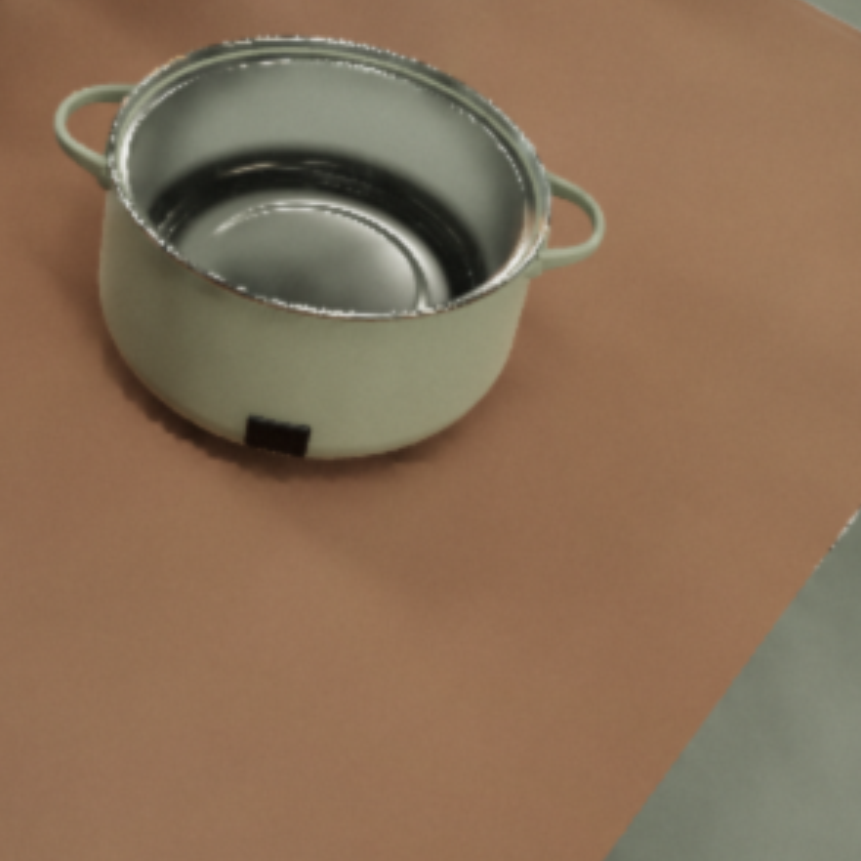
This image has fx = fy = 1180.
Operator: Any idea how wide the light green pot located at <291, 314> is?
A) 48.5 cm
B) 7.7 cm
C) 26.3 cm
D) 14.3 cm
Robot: C) 26.3 cm
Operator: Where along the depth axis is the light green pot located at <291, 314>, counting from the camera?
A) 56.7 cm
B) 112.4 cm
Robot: A) 56.7 cm
